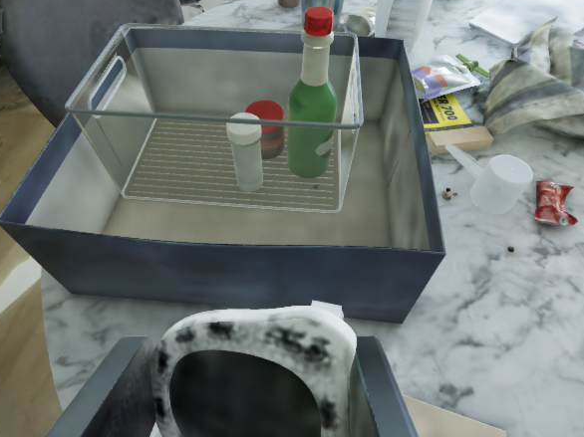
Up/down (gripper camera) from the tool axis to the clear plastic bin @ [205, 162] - up
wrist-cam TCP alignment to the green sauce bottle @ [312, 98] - 31 mm to the right, then 72 mm up
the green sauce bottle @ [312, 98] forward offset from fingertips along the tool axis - 280 mm
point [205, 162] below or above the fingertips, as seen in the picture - above
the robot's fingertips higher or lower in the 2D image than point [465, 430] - higher
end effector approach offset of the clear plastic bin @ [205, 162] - 273 mm
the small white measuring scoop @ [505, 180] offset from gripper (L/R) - 226 mm to the right
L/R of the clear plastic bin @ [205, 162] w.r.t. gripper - left
